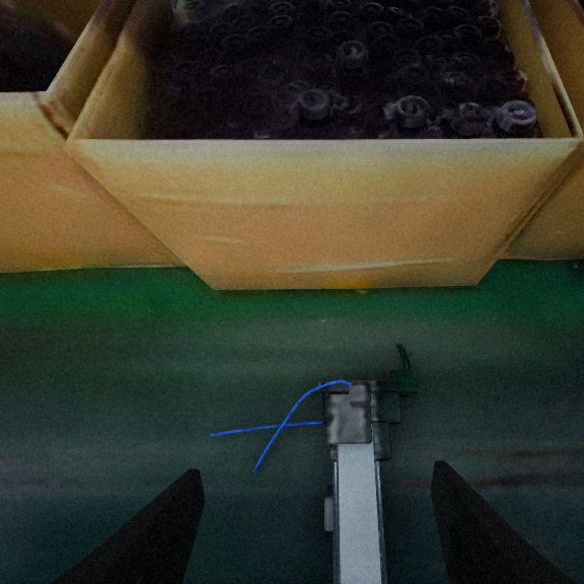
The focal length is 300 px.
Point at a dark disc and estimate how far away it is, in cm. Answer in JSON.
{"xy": [471, 123], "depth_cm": 18.2}
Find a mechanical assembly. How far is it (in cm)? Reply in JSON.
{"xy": [363, 421], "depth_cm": 21.9}
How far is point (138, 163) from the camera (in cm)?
17.7
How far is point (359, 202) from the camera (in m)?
0.206
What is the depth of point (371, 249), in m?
0.255
